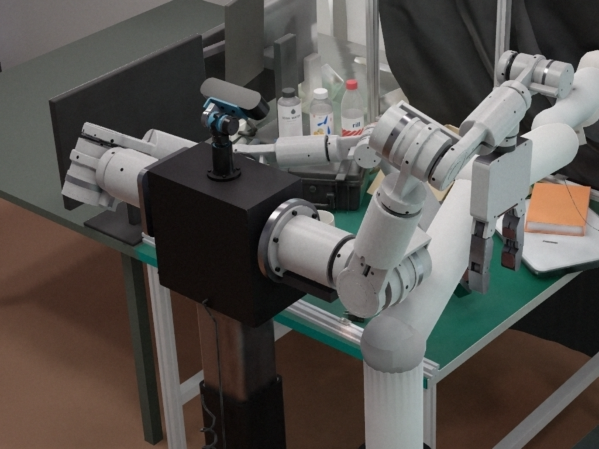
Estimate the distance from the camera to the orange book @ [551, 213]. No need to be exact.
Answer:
12ft
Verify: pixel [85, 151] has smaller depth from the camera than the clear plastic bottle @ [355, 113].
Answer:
Yes
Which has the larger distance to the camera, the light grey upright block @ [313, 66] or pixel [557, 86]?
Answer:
The light grey upright block @ [313, 66]
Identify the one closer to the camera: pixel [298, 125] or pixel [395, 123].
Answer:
Pixel [395, 123]
